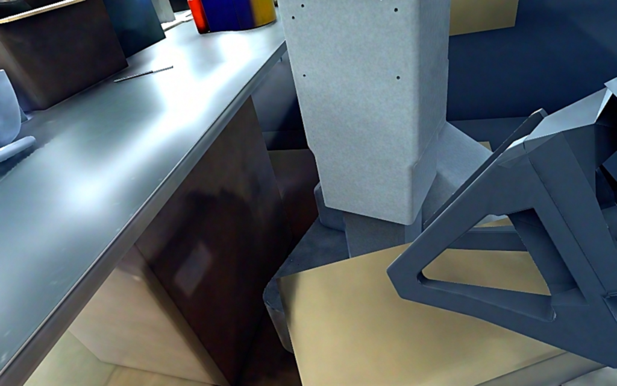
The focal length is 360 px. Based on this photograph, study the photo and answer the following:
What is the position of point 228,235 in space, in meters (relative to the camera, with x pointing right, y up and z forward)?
(-0.198, -0.105, 0.883)

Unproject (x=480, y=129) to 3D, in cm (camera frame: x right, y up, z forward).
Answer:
(80.5, 29.7, 166.4)

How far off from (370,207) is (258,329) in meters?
0.63

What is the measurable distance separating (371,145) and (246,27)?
1.252 feet

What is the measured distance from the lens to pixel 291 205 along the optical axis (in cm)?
146.5

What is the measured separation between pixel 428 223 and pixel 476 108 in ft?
6.16

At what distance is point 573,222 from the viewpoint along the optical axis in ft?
0.30

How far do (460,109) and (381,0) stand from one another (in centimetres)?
163.8

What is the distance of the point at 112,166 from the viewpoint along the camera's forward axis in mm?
339

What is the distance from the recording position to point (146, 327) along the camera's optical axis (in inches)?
31.76

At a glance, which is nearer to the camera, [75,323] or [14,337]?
[14,337]

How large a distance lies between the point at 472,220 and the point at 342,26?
0.38m

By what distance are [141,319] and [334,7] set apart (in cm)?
73.5

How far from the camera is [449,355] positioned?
43.1 centimetres

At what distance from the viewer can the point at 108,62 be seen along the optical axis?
2.003ft

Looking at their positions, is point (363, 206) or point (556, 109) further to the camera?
point (556, 109)

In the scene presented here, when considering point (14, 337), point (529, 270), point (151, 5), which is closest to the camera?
point (14, 337)

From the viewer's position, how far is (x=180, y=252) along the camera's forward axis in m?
0.71

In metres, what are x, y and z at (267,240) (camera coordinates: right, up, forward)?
(-0.128, -0.147, 1.102)

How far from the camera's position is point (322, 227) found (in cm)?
97.0

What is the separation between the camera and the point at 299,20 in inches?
17.96

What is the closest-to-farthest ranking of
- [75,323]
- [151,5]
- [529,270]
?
1. [529,270]
2. [151,5]
3. [75,323]
